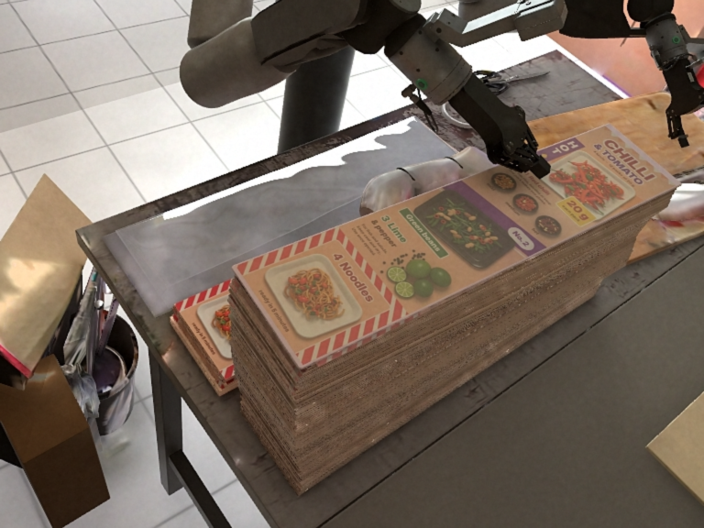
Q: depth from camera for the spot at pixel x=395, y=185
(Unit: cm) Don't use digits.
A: ninety-nine centimetres
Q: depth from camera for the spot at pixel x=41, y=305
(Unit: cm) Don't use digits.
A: one hundred thirty-one centimetres
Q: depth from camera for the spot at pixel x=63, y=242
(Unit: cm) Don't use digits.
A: one hundred forty-five centimetres
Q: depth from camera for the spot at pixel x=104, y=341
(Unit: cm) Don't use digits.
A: one hundred fifty-three centimetres
